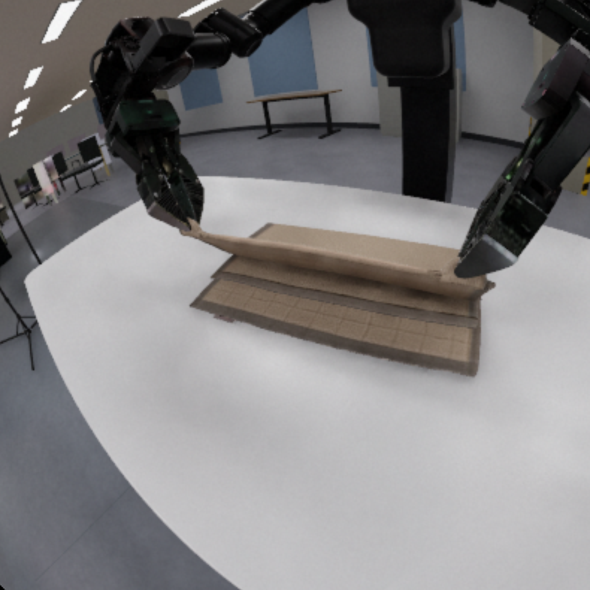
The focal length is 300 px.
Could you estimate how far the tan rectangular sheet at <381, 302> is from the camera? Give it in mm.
316
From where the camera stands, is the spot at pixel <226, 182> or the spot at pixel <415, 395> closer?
spot at pixel <415, 395>
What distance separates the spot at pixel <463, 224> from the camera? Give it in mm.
421
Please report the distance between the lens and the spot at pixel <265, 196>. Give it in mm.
618
